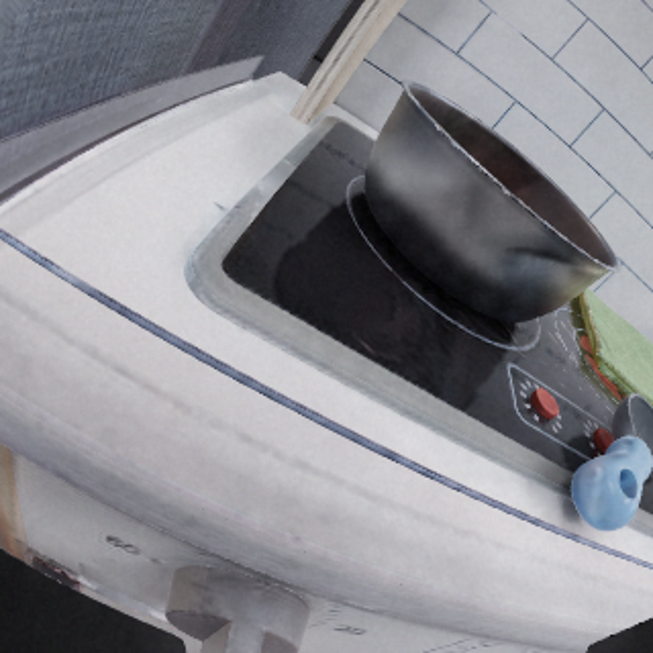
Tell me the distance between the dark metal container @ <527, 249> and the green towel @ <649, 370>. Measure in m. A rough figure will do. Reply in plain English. approx 0.17 m
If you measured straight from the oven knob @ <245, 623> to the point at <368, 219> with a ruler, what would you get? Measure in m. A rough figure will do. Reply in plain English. 0.15 m or so.
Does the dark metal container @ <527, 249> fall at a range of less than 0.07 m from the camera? No.
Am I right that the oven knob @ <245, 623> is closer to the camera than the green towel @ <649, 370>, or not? Yes.
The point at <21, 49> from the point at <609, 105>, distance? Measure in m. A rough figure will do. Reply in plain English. I get 0.33 m.
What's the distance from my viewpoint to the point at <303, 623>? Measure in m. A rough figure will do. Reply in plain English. That's 0.11 m.
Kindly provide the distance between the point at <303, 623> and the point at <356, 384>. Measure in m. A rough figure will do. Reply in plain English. They're about 0.07 m apart.
